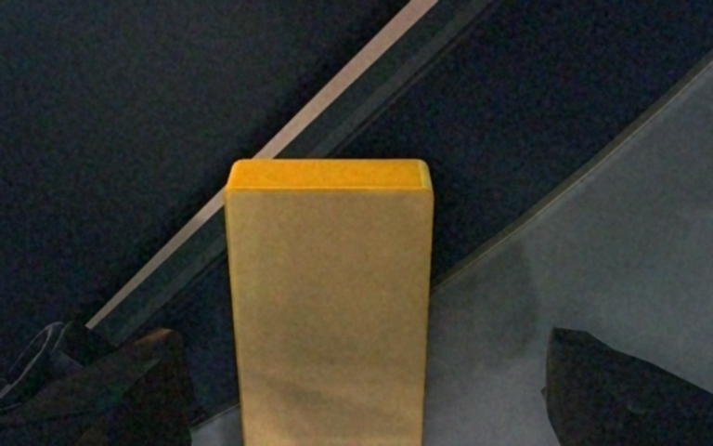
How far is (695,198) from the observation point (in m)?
0.126

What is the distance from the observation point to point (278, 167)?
0.119 meters

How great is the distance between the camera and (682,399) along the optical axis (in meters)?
0.102

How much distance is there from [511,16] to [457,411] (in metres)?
0.069

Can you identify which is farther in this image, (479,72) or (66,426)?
(479,72)

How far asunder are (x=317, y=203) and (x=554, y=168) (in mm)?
37

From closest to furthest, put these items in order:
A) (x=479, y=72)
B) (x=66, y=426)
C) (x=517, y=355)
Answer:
(x=66, y=426) → (x=479, y=72) → (x=517, y=355)

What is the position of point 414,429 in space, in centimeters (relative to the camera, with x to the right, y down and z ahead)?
(0.9, 3.3, 13.3)

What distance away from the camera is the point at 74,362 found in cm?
13.4

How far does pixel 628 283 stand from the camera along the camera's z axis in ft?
0.438

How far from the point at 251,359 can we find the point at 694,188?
0.072 meters

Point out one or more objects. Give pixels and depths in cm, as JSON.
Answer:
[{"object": "yellow block", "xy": [325, 336], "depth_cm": 12.5}]

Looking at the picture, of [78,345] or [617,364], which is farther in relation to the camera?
[78,345]

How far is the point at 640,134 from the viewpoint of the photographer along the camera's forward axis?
0.120m

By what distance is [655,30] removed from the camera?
0.115 meters

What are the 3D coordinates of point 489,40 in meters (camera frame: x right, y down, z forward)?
(0.019, -0.025, 0.116)

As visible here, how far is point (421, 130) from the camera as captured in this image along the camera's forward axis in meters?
0.122

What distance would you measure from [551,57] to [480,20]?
1.2cm
